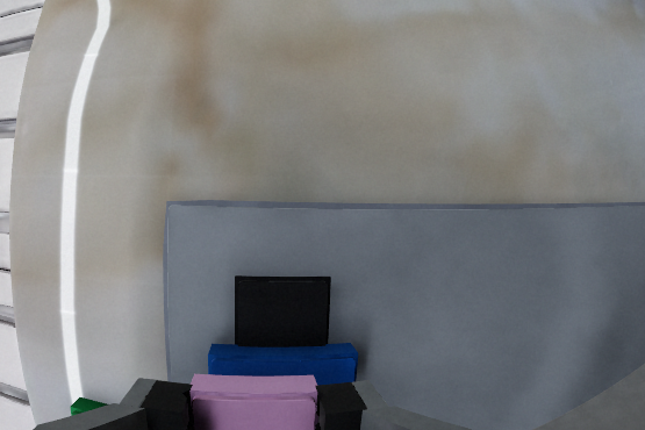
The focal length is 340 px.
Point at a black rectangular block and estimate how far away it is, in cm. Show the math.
Pixel: (277, 320)
Opposite edges: (235, 311), (330, 311)
Span in the image = 330 − 235 = 95 px
Physical span ≈ 3.2 cm
Distance = focal length × physical span ÷ span in the image = 340 × 3.2 ÷ 95 = 11.5 cm
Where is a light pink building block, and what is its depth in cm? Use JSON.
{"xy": [259, 413], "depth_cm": 6.9}
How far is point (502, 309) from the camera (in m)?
0.115
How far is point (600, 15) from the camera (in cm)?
14.3
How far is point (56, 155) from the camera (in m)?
0.113
